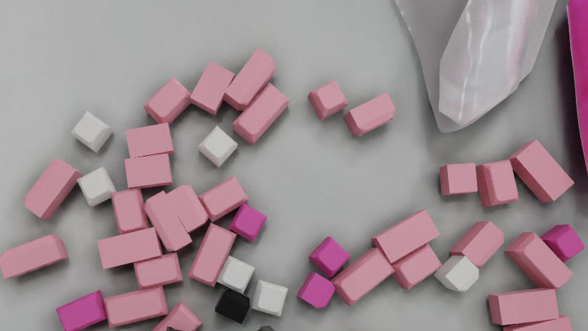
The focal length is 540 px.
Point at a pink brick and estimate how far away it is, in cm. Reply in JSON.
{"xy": [169, 223], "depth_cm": 15.2}
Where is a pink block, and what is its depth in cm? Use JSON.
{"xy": [62, 172], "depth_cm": 15.3}
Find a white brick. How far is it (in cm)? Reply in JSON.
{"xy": [450, 275], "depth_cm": 15.3}
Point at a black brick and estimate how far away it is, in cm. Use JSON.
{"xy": [230, 307], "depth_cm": 15.1}
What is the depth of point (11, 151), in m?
0.162
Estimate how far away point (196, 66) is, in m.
0.165
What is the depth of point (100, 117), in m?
0.163
